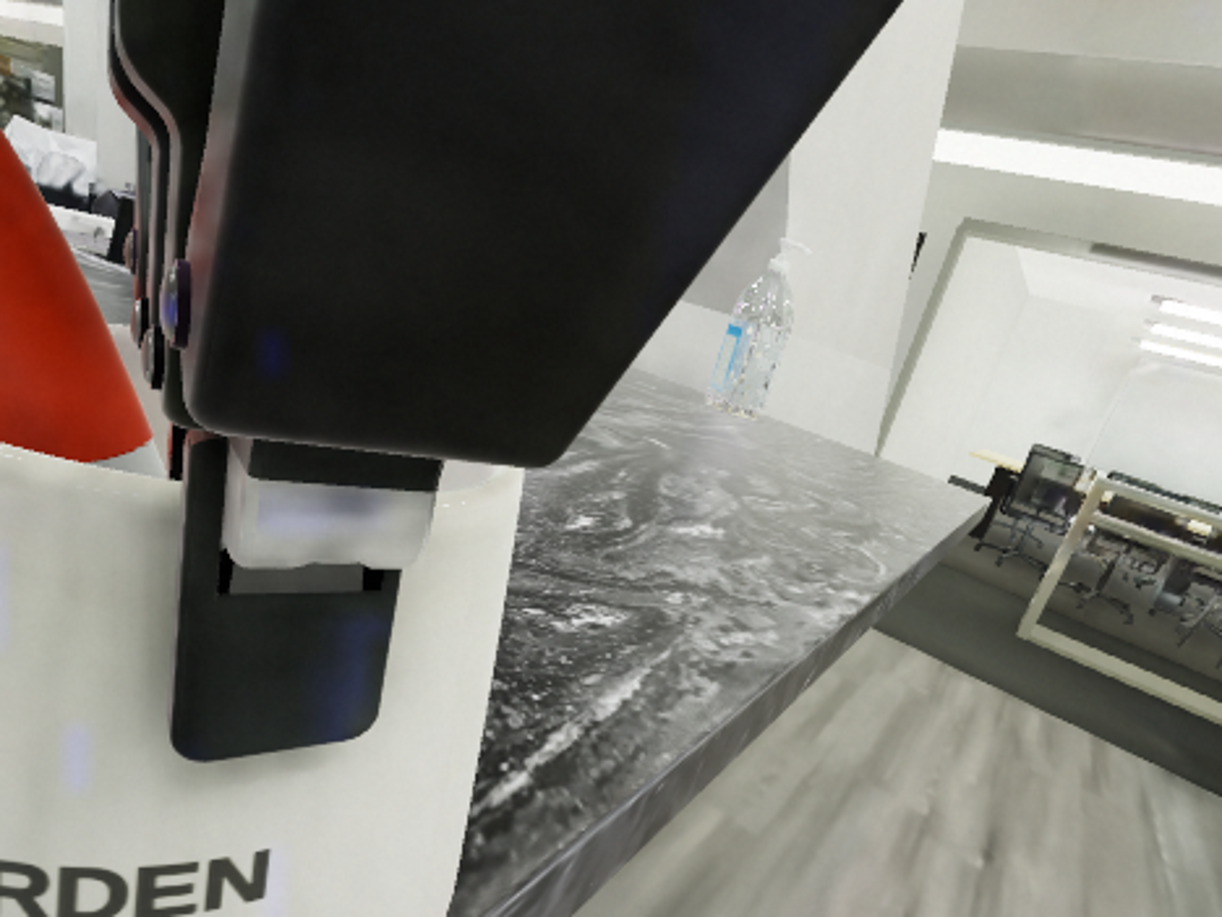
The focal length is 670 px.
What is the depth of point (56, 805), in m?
0.077
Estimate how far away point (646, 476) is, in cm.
59.3
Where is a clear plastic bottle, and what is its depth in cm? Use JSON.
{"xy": [763, 327], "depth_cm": 114.8}
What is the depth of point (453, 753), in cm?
11.5
